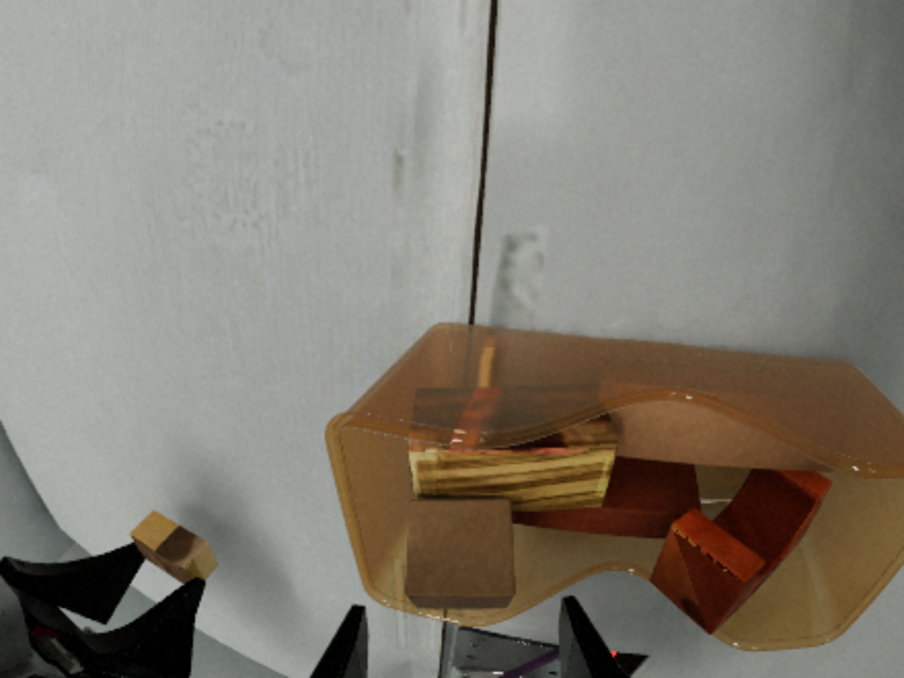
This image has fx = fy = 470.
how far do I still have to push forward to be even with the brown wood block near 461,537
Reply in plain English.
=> The approach-axis offset between the TCP and the brown wood block near 461,537 is 0.021 m.
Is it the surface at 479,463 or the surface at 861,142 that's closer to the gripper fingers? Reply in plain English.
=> Out of the surface at 479,463 and the surface at 861,142, the TCP is closer to the surface at 479,463.
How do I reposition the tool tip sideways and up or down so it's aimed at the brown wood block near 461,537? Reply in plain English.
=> Lining the jaws up with the brown wood block near 461,537 requires a translation of 0.002 m to the left and 0.018 m up.
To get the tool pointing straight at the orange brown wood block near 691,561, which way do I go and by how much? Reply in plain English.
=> For a straight-on approach to the orange brown wood block near 691,561, shift the end effector 0.063 m to the right and 0.011 m up.
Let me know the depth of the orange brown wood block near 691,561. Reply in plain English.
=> The image puts the orange brown wood block near 691,561 at a depth of 0.107 m.
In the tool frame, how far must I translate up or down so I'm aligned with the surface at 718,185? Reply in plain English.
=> The TCP, moving up or down in the tool frame to center on the surface at 718,185, needs to go 0.116 m up.
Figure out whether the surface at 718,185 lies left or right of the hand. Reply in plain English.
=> With respect to the fingers, the surface at 718,185 is located on the right.
